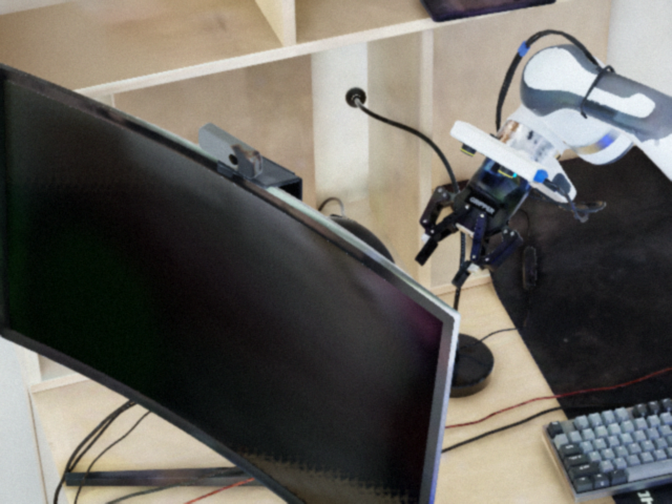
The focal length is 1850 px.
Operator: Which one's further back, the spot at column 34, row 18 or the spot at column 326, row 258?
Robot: The spot at column 34, row 18
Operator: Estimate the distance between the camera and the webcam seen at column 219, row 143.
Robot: About 2.11 metres
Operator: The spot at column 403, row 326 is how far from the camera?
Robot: About 2.01 metres
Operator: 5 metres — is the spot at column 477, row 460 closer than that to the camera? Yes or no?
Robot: Yes
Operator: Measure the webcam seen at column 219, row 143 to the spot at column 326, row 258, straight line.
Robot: About 0.18 metres
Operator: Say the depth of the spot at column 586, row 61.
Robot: About 2.31 metres
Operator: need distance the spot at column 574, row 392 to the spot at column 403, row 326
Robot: About 0.68 metres
